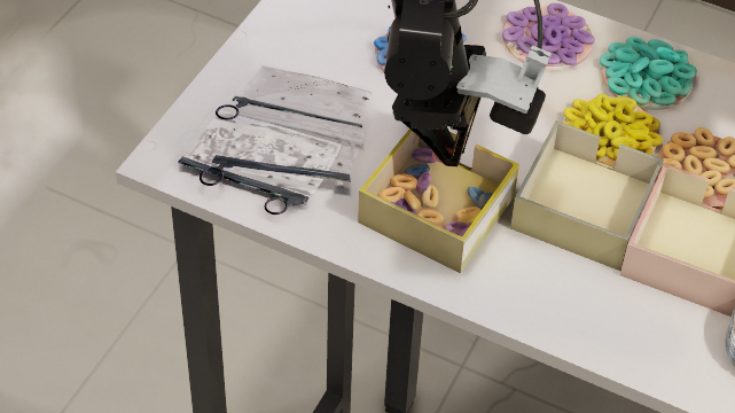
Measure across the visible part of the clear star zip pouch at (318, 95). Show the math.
Physical span ≈ 14.1 cm
Edges: (236, 91), (371, 98)
Span in pixels = √((371 − 236)² + (98 − 91)²) = 135 px
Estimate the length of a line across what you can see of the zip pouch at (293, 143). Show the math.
Physical span ≈ 14.3 cm
Edges: (222, 145), (362, 142)
Span in pixels = √((362 − 222)² + (145 − 142)²) = 140 px
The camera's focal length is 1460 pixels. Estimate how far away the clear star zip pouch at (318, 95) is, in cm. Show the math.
Depth = focal length × physical span / span in pixels = 1460 × 14.1 / 135 = 152.5 cm
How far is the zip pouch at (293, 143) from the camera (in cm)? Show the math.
Depth = focal length × physical span / span in pixels = 1460 × 14.3 / 140 = 149.1 cm
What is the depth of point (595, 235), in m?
1.402
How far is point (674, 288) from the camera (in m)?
1.398
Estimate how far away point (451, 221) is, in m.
1.438
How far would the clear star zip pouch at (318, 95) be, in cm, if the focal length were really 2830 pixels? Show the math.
Depth = focal length × physical span / span in pixels = 2830 × 14.1 / 135 = 295.6 cm
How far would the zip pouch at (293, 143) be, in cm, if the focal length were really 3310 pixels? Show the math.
Depth = focal length × physical span / span in pixels = 3310 × 14.3 / 140 = 338.1 cm
